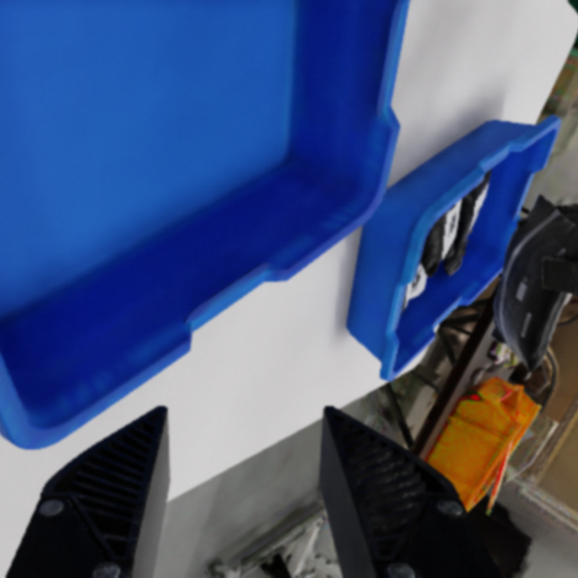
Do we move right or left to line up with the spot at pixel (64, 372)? left
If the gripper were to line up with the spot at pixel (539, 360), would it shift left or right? right
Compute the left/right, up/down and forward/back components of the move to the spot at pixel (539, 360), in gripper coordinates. 24.8 centimeters to the right; 11.4 centimeters down; 29.1 centimeters forward
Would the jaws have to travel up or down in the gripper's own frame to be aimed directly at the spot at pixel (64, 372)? down
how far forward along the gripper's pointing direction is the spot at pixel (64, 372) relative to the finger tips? 14.3 centimeters
